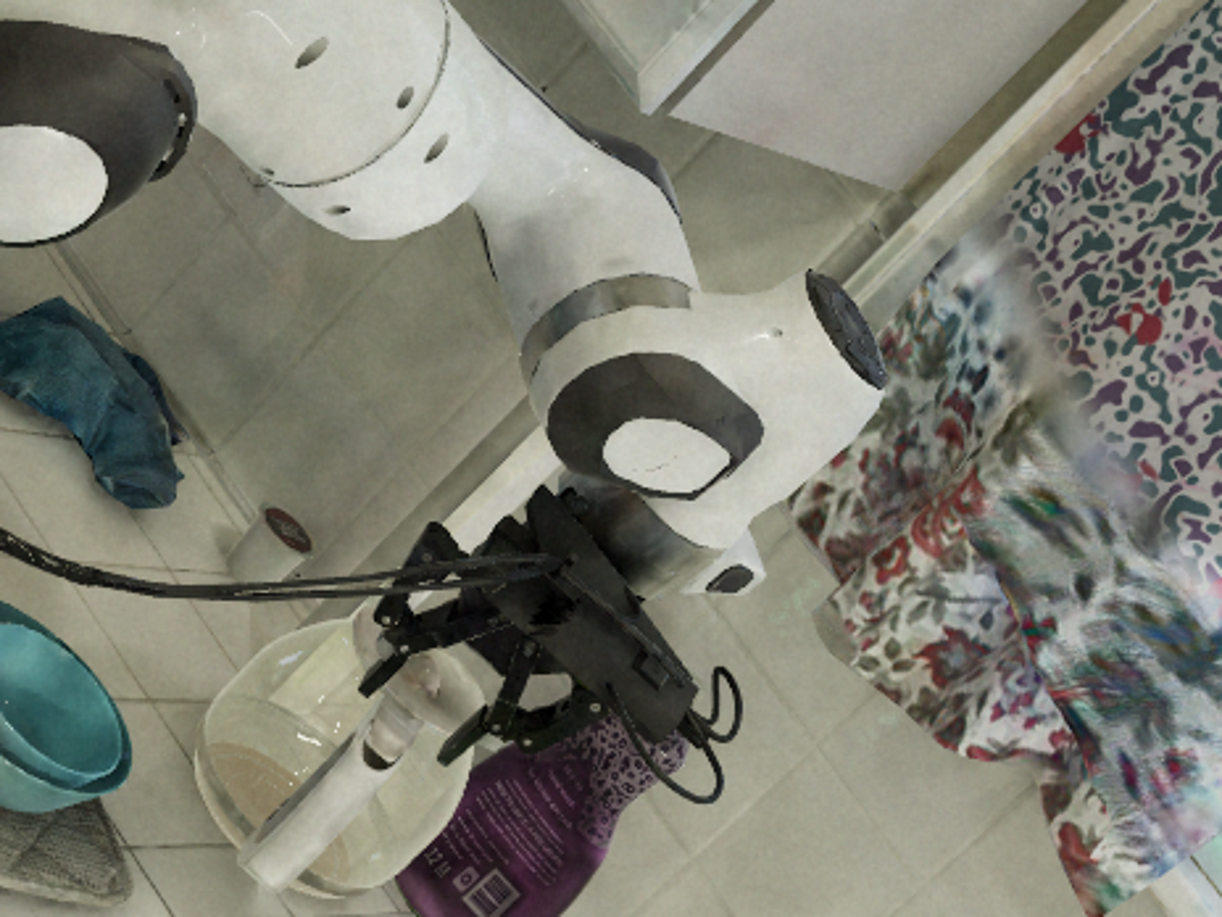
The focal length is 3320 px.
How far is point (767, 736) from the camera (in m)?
2.048
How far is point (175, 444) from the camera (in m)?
2.232
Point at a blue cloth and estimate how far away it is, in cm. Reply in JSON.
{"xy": [111, 399], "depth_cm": 215.3}
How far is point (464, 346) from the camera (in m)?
2.157
